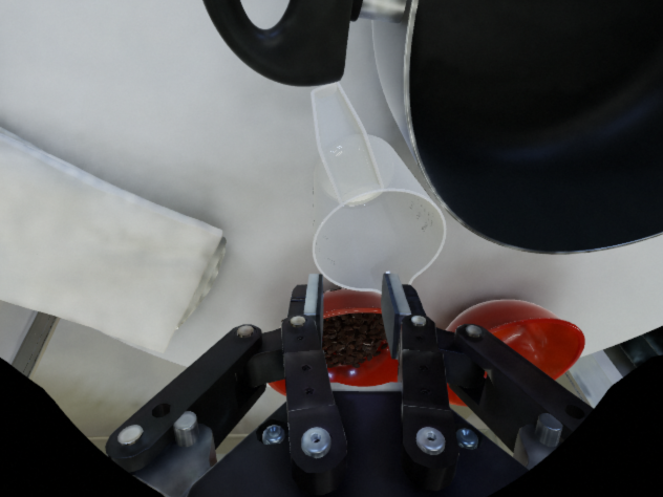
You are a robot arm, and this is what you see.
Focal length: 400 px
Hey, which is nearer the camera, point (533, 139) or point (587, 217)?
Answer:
point (587, 217)
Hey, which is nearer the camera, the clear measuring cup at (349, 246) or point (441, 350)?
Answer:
point (441, 350)
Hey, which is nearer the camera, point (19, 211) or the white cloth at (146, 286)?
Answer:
point (19, 211)
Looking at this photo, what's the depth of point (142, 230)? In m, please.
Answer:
approx. 0.279 metres
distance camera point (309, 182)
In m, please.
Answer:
approx. 0.305 metres
